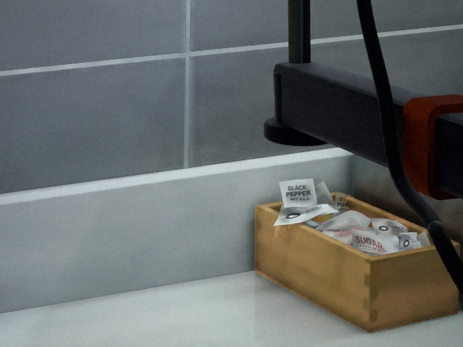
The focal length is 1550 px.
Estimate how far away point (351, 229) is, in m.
1.291
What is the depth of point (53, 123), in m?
1.289
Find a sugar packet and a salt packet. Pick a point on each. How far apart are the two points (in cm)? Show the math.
Sugar packet: pixel (361, 239), depth ≈ 128.2 cm
Salt packet: pixel (385, 228), depth ≈ 131.6 cm
Offset in the image plane ≈ 2.5 cm
Depth offset = 131.6 - 128.2 = 3.4 cm
Straight-line distance = √(offset in the image plane² + depth offset²) = √(2.5² + 3.4²) = 4.2 cm
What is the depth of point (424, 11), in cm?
143.0
